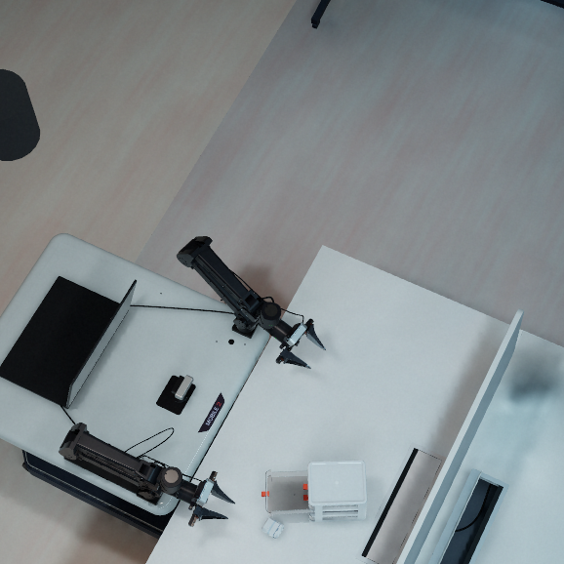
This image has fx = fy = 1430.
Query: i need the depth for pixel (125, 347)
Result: 4.46 meters
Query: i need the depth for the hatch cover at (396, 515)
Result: 4.18 meters
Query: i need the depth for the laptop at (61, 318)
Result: 4.48 meters
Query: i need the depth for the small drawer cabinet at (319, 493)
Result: 4.06 meters
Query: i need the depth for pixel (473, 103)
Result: 5.73 meters
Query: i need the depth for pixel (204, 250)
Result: 4.28 meters
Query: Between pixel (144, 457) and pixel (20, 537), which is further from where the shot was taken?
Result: Pixel (20, 537)
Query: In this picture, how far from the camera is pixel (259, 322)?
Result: 4.27 meters
